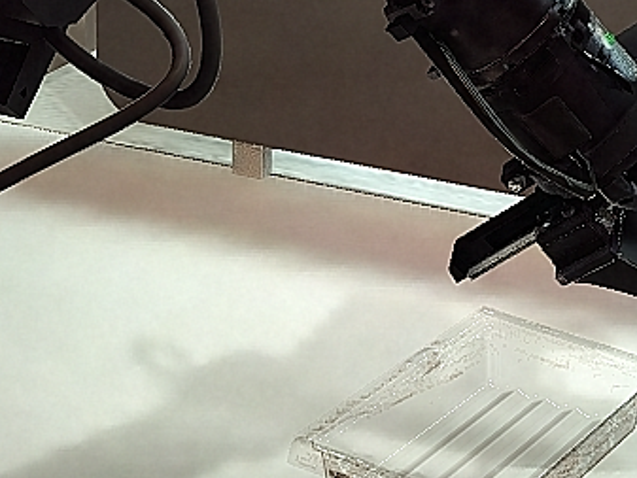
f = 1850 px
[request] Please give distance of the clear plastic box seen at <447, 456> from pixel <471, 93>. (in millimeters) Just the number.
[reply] 207
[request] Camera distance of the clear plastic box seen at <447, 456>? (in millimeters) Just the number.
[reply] 819
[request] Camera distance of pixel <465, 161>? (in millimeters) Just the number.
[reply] 1064
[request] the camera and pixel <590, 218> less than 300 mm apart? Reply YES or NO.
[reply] NO
